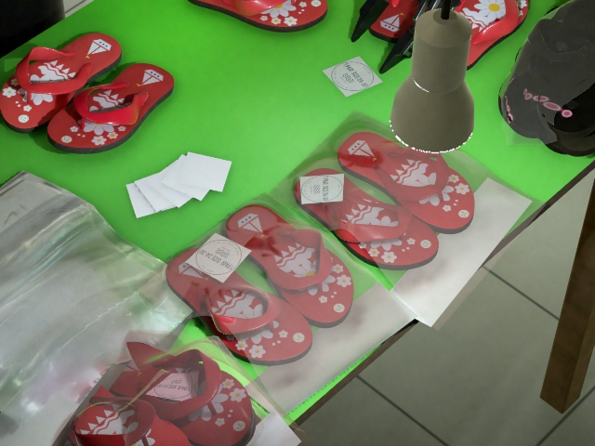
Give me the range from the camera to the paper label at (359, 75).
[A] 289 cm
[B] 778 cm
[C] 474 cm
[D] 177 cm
[D]
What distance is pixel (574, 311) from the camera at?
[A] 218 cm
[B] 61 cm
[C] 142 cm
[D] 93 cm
[A]
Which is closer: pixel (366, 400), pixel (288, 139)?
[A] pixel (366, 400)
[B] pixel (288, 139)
[B]
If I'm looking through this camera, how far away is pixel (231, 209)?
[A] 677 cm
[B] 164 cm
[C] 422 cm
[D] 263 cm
[B]
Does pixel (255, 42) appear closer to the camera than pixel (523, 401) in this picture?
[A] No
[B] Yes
[B]
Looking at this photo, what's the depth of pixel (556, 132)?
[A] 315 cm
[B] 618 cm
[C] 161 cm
[C]
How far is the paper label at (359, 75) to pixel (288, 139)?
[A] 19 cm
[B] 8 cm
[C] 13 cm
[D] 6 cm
[C]
